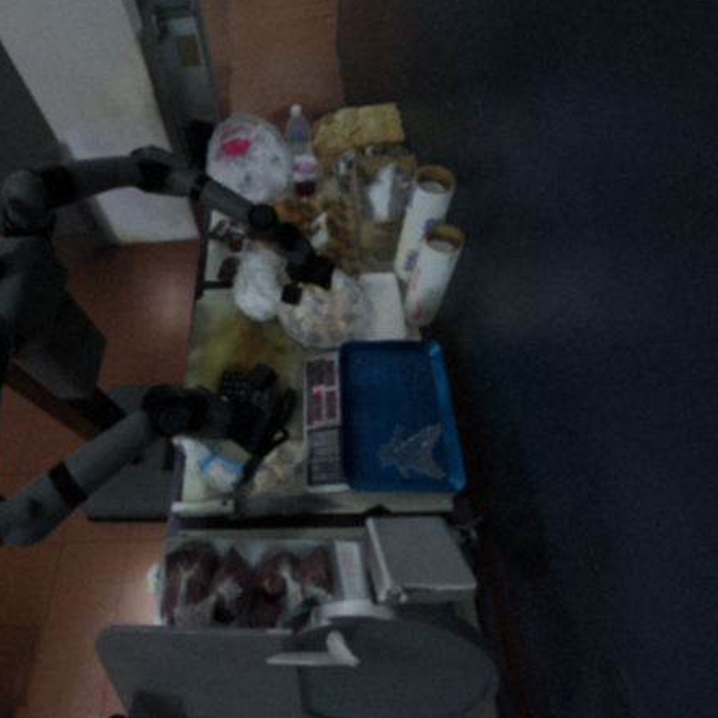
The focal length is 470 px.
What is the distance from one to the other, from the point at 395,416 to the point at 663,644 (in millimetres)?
543

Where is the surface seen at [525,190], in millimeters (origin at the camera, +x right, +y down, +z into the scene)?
(249, -269, 745)

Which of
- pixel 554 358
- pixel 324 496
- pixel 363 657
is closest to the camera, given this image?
pixel 363 657

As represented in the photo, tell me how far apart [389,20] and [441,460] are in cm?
142.9

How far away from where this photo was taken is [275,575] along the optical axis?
878 millimetres

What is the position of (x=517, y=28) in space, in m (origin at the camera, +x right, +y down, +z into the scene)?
(0.239, -0.512, 0.692)

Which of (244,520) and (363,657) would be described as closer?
(363,657)

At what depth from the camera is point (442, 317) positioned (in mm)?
1255

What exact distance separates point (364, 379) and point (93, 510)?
1148 millimetres

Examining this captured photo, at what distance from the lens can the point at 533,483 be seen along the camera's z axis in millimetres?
865

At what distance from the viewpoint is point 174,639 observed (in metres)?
0.631

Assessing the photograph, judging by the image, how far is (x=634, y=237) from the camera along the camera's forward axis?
53.8 cm

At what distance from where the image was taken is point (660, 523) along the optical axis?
0.583 m

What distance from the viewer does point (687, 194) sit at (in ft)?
1.517

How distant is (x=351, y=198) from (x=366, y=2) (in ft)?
3.858

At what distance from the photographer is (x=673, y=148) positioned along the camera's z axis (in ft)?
1.532

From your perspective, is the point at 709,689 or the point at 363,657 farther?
the point at 363,657
